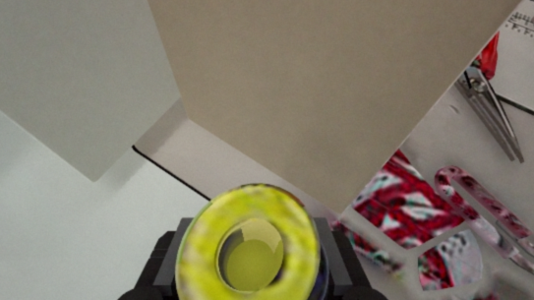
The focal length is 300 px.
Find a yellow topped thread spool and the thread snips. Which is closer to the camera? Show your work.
Yellow topped thread spool: at (246, 263), depth ~ 9.3 cm
Thread snips: at (446, 172), depth ~ 18.5 cm
Depths: 9.3 < 18.5
Closer: yellow topped thread spool
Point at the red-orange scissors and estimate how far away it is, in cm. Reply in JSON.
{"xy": [482, 96], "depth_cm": 21.0}
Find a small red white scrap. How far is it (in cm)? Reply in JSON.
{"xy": [461, 260], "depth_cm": 17.2}
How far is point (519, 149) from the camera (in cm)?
19.3
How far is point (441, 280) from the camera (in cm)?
16.8
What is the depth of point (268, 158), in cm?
18.1
